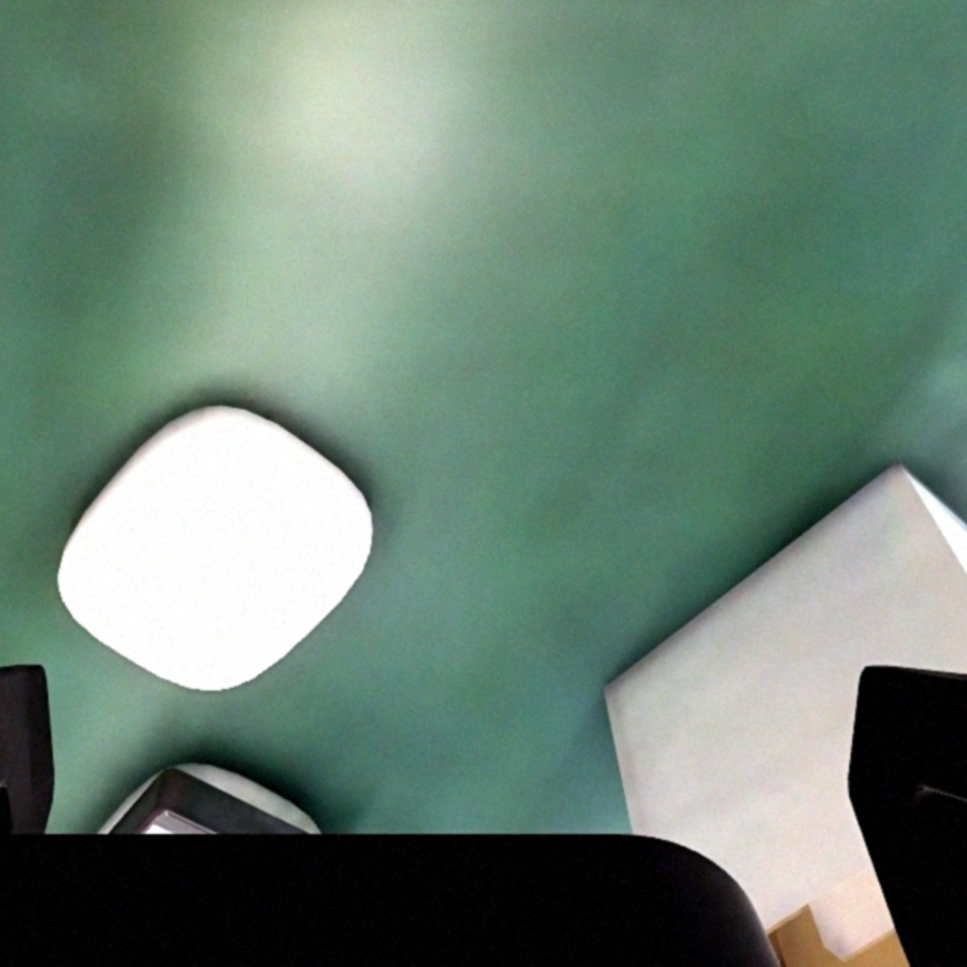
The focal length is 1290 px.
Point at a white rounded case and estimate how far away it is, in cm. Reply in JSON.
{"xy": [234, 567], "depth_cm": 32.8}
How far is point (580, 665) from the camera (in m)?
0.37
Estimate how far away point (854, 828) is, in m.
0.28
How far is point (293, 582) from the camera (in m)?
0.33
